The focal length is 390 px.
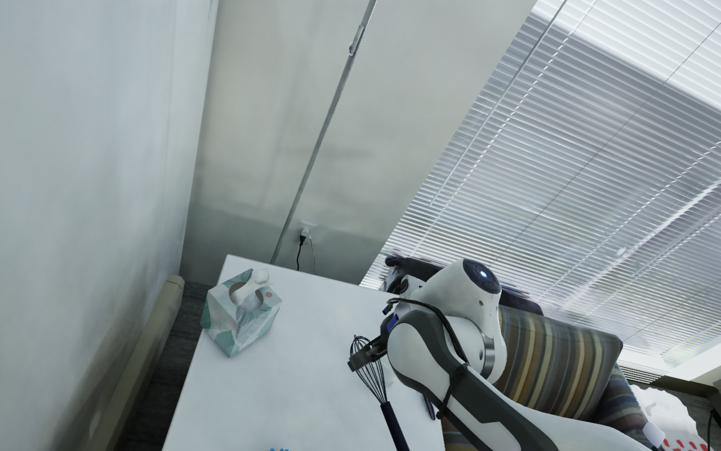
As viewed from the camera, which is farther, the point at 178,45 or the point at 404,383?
the point at 178,45

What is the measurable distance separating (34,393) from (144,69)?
547 mm

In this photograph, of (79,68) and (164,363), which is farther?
(164,363)

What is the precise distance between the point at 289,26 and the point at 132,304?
0.861 m

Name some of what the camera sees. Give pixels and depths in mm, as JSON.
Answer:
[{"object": "long thin metal pole", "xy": [368, 12], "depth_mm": 746}, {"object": "black whisk", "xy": [390, 420], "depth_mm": 753}]

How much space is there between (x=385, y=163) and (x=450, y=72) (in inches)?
14.05

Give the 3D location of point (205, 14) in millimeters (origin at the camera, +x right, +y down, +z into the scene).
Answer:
(-368, -500, 916)

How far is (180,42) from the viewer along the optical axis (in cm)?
79.8

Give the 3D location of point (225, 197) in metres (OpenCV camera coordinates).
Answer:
(-0.497, -0.105, 1.425)

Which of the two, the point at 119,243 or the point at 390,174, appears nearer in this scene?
the point at 119,243

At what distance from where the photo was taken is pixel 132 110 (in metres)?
0.656

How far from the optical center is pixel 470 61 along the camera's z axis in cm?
111.4

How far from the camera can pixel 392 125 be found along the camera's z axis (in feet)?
4.083

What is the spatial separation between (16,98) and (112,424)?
3.436ft

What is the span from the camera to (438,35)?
3.499 feet

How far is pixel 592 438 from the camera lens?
1.222 ft

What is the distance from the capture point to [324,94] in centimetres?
117.2

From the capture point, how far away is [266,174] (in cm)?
136.1
